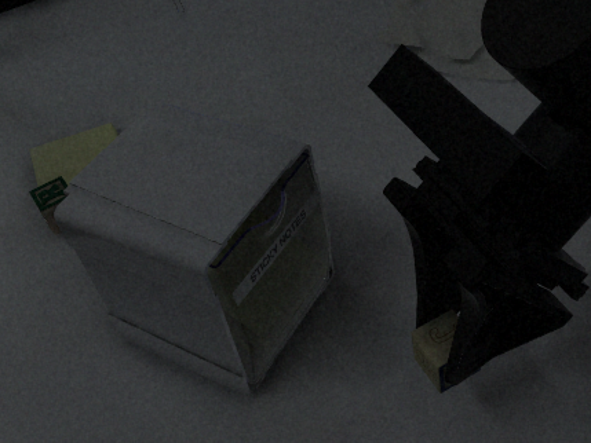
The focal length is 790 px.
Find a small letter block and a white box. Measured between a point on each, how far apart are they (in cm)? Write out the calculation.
Small letter block: pixel (426, 346), depth ≈ 45.0 cm
White box: pixel (156, 279), depth ≈ 47.3 cm
Difference in the image plane ≈ 16.3 cm
Depth difference = 47.3 − 45.0 = 2.3 cm
Straight-line distance = √(difference in the image plane² + depth difference²) = √(16.3² + 2.3²) = 16.5 cm
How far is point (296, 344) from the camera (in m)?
0.56
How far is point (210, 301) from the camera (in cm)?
45.8
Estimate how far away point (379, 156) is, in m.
0.69
